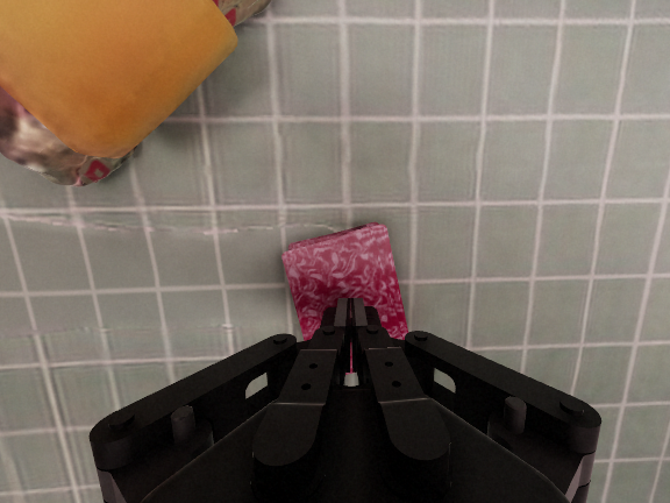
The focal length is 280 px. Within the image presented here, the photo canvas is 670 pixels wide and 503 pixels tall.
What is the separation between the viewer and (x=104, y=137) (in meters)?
0.107

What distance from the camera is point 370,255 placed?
0.532 ft

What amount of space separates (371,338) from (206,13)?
12.0 centimetres

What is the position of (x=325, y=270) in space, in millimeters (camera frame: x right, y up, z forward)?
(-3, -12, 166)

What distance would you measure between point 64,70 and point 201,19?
4.6cm

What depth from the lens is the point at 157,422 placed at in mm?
74

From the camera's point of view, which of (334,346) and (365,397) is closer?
(365,397)

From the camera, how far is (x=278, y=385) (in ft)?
0.346

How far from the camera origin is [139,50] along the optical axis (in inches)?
3.71

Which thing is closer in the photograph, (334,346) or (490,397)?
(490,397)

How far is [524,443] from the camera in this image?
66 mm

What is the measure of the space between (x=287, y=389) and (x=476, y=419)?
58 millimetres

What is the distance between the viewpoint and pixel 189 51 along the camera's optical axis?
97 mm

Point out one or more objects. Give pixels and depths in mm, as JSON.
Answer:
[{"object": "playing card", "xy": [384, 253], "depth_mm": 164}]

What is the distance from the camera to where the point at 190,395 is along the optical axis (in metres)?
0.082

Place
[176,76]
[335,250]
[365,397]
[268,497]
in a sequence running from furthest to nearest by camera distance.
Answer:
[335,250]
[176,76]
[365,397]
[268,497]

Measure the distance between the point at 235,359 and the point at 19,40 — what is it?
0.387 ft

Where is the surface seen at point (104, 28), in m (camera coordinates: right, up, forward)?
(-0.068, 0.067, 0.094)
